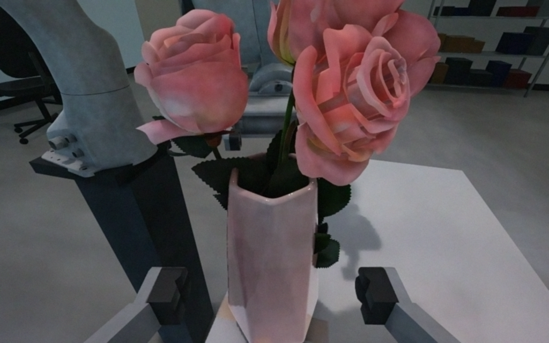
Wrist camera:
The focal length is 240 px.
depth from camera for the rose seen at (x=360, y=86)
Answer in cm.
9.1 centimetres

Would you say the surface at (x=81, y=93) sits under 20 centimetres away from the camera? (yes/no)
no

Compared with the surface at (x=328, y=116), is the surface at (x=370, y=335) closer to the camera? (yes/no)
no

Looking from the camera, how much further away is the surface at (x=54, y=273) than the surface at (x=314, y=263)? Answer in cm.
94.6 centimetres

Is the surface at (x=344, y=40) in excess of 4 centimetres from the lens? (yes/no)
yes

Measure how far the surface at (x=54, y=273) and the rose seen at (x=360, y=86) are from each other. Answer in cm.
159.7 centimetres

